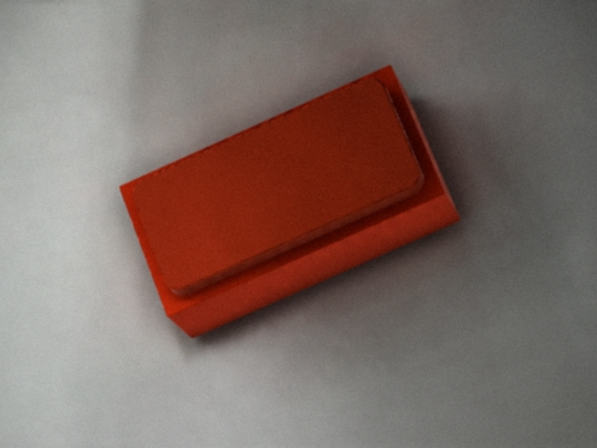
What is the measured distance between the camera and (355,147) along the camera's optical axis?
0.514m

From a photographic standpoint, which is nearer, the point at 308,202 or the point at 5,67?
the point at 308,202

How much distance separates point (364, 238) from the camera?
518 millimetres

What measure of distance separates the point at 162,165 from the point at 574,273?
96 millimetres

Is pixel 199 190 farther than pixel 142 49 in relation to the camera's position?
No

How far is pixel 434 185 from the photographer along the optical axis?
51.2cm

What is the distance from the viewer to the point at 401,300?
52.8cm

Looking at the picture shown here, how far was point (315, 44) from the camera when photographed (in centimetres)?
55.0

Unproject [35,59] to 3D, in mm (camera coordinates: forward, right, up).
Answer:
(565, -60, 38)

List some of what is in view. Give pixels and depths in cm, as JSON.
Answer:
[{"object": "red building block toy", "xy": [228, 260], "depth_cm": 51.3}]

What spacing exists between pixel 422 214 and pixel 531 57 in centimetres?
4.7

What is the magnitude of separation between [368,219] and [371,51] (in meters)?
0.049

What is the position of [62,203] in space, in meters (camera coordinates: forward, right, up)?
(0.553, -0.053, 0.005)

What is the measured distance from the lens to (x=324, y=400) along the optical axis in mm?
525

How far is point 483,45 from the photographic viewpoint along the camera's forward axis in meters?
0.540

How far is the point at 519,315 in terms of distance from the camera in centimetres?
52.1

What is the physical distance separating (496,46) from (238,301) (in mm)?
81
